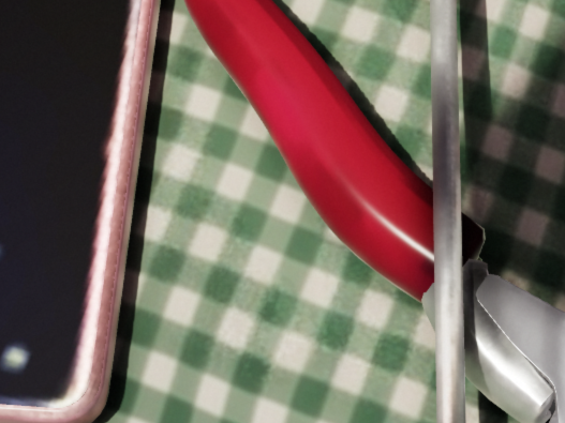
- Range to the red handled hole punch pliers at [338, 151]? Roughly is fine.
- roughly 49 centimeters
- How far off is pixel [409, 73] from pixel [339, 132]? Roughly is fine.
- roughly 4 centimeters
- Camera-to-pixel [227, 362] range? Roughly is fine.
- roughly 50 centimeters
